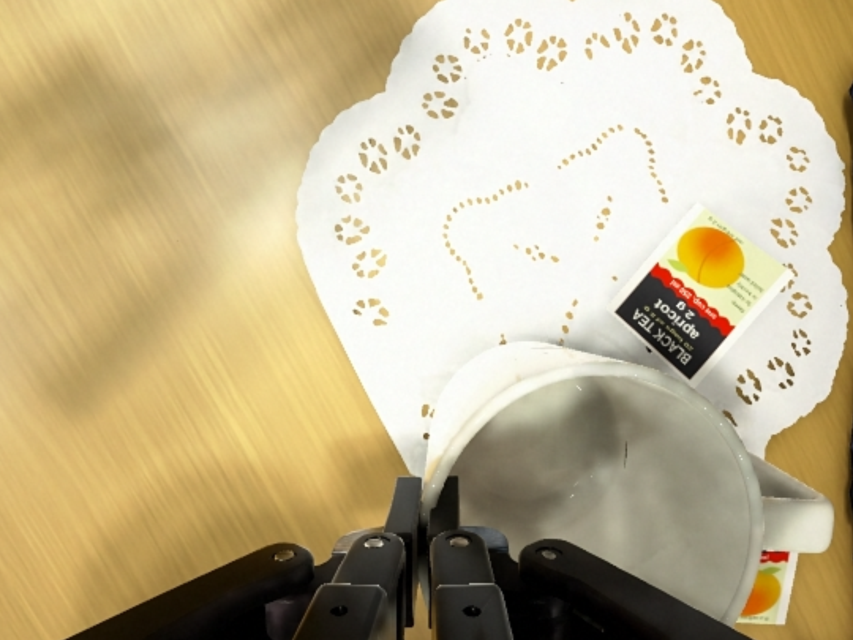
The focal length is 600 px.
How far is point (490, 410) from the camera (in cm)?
15.1
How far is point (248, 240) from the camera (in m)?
0.24
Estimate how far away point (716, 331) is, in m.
0.26
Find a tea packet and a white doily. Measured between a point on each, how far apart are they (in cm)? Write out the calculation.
Tea packet: pixel (706, 263), depth: about 25.9 cm
White doily: pixel (424, 338), depth: about 25.1 cm
Difference in the image plane: about 12.7 cm
Depth difference = 25.9 - 25.1 = 0.8 cm
Distance = sqrt(difference in the image plane^2 + depth difference^2) = sqrt(12.7^2 + 0.8^2) = 12.7 cm
